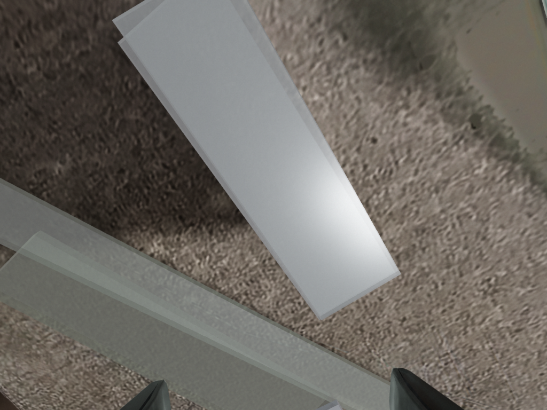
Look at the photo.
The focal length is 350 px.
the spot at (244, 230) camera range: 15.6 cm.
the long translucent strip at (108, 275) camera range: 14.8 cm.
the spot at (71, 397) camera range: 17.7 cm.
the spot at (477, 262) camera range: 16.9 cm.
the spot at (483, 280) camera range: 17.2 cm.
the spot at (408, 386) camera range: 7.6 cm.
